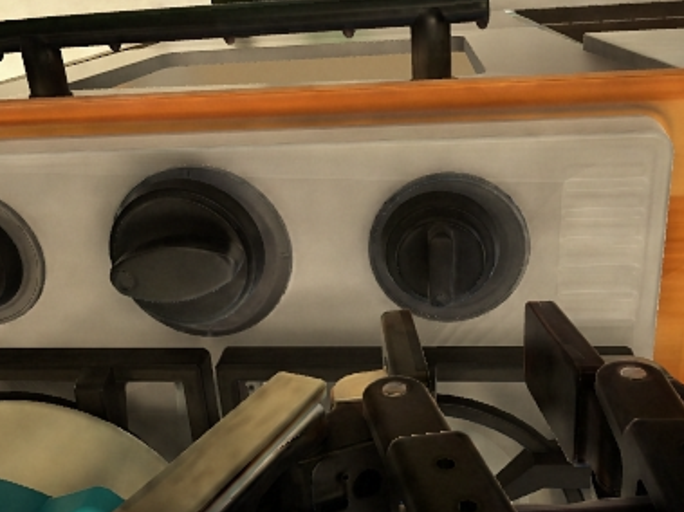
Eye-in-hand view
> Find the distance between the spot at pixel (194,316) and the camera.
8.9 inches
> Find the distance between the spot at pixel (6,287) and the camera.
9.2 inches
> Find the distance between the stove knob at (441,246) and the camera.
7.8 inches
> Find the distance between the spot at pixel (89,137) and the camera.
9.1 inches
